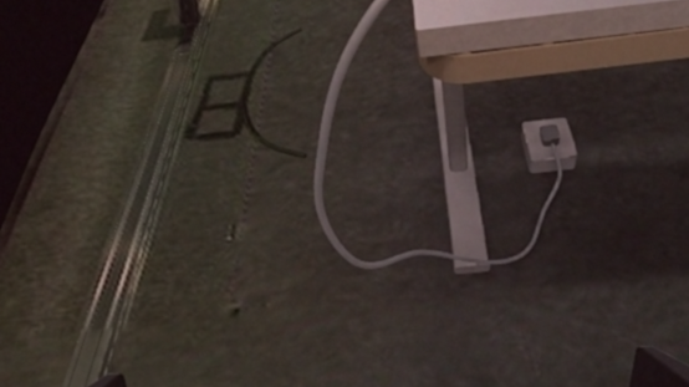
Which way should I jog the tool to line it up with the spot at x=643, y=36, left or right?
Right
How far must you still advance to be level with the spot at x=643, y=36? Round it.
19 centimeters
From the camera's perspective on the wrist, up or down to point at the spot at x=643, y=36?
Up
